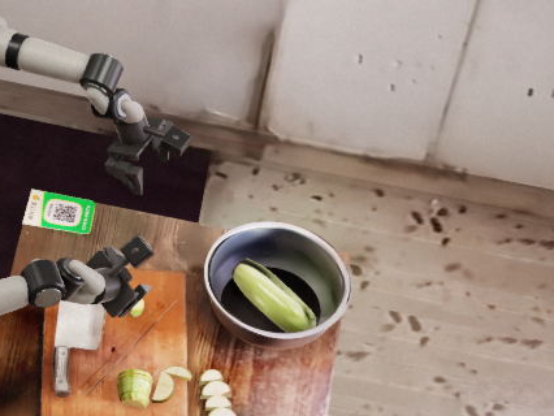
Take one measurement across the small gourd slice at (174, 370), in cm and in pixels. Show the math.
Physical size ~ 4.7 cm
Edges: (165, 368), (191, 375)
Size in the image = sqrt((191 - 165)**2 + (375 - 368)**2) = 27 px
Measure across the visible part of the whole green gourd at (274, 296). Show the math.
Physical size ~ 6.3 cm
Edges: (261, 310), (285, 286)
Size in the image = sqrt((285 - 261)**2 + (310 - 286)**2) = 34 px
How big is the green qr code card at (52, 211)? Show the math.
Physical size ~ 12.3 cm
Edges: (27, 206), (93, 219)
Size in the image = sqrt((93 - 27)**2 + (219 - 206)**2) = 67 px
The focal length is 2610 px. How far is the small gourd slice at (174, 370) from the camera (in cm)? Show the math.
Distance = focal length * physical size / size in the image = 2610 * 4.7 / 27 = 454.3 cm
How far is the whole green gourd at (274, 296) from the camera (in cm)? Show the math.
Distance = focal length * physical size / size in the image = 2610 * 6.3 / 34 = 483.6 cm
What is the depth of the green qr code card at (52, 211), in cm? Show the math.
Distance = focal length * physical size / size in the image = 2610 * 12.3 / 67 = 479.1 cm
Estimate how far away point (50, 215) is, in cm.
479.6
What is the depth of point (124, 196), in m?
5.814
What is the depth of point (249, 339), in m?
4.629
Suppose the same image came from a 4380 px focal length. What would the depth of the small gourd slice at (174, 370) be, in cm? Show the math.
Distance = focal length * physical size / size in the image = 4380 * 4.7 / 27 = 762.4 cm
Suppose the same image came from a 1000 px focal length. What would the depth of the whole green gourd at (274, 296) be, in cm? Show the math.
Distance = focal length * physical size / size in the image = 1000 * 6.3 / 34 = 185.3 cm
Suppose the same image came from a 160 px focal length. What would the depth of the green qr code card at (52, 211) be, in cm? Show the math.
Distance = focal length * physical size / size in the image = 160 * 12.3 / 67 = 29.4 cm
